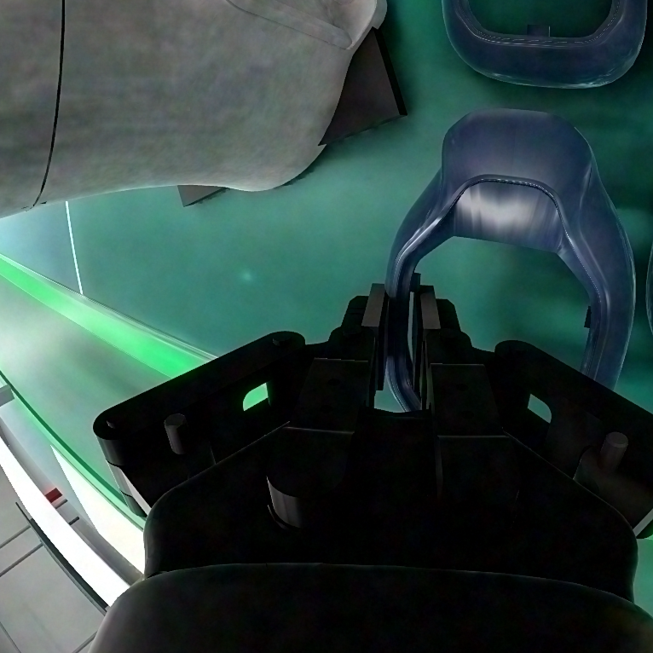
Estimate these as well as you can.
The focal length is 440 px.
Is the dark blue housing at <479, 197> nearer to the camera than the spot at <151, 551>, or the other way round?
The spot at <151, 551>
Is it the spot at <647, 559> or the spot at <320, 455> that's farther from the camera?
The spot at <647, 559>
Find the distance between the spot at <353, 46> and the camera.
6.9 inches
